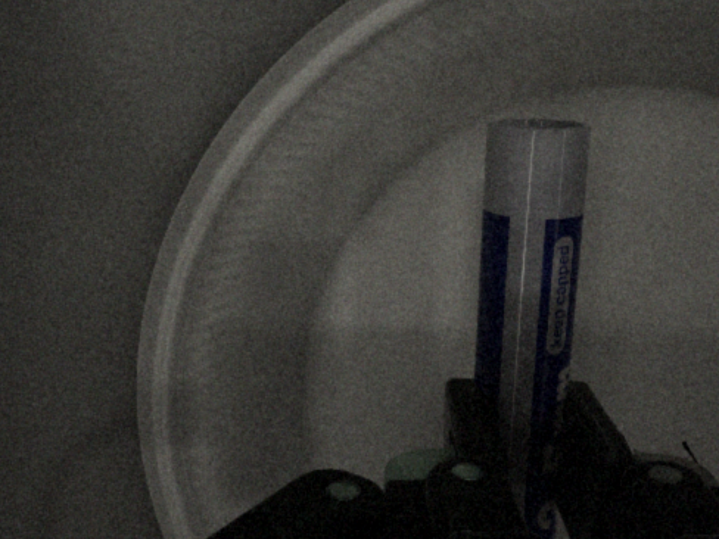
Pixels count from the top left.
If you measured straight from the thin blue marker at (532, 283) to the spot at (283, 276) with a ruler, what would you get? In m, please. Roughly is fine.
0.07m.
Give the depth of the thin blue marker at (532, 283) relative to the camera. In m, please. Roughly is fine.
0.15m.
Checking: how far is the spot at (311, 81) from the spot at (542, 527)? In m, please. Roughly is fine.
0.10m.
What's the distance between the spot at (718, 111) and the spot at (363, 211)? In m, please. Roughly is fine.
0.08m.
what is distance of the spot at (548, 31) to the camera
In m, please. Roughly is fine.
0.18m.
